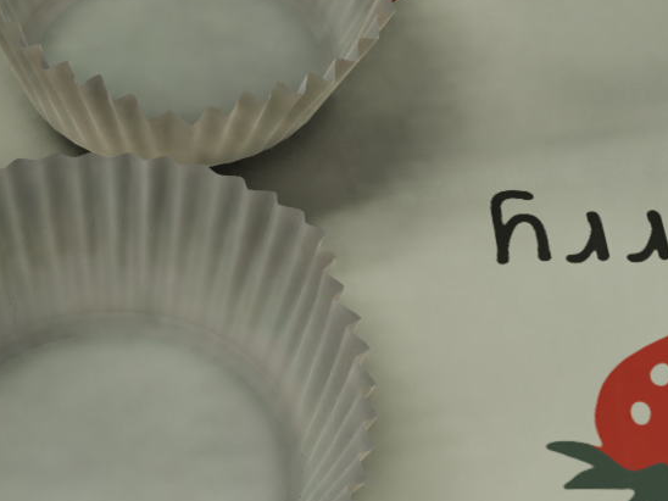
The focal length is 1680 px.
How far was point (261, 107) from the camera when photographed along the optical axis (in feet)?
0.845

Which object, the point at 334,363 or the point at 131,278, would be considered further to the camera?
the point at 131,278

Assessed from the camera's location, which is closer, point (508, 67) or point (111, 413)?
point (111, 413)

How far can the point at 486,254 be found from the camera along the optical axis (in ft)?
0.904

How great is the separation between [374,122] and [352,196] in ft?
0.061

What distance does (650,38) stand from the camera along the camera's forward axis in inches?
12.35

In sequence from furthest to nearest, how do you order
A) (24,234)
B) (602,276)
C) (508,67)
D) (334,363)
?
(508,67) > (602,276) > (24,234) > (334,363)

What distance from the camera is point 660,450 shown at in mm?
251

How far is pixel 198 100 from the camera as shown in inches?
11.56

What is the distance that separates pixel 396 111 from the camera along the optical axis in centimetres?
29.7

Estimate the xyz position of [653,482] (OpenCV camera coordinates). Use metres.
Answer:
(0.046, 0.034, 0.247)

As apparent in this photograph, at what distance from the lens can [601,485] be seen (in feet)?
0.807

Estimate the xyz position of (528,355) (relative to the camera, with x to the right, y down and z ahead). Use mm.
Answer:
(30, 16, 262)

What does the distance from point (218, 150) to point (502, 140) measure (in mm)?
52

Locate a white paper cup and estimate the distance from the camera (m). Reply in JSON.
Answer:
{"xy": [120, 485], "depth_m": 0.239}

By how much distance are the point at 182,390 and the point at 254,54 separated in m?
0.077

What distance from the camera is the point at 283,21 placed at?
30.9 cm
